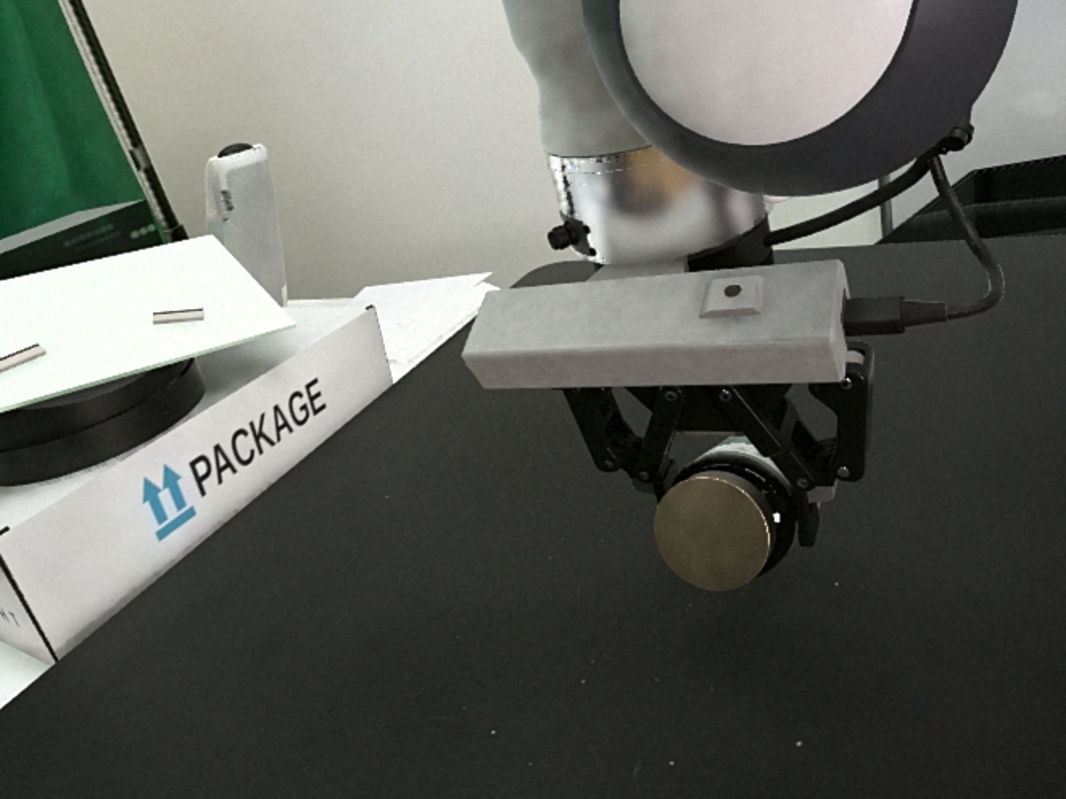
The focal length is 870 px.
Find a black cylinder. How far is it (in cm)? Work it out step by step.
Pixel: (44, 453)
Endpoints: (74, 391), (95, 465)
Size in the image = √((95 - 74)² + (465 - 391)²) = 77 px
True size ≈ 6.0 cm
Depth = focal length · true size / size in the image = 870 · 6.0 / 77 = 67.8 cm
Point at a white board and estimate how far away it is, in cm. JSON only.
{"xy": [105, 306], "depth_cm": 77.5}
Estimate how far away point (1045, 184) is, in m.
1.379
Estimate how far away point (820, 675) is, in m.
0.436
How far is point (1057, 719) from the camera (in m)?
0.383
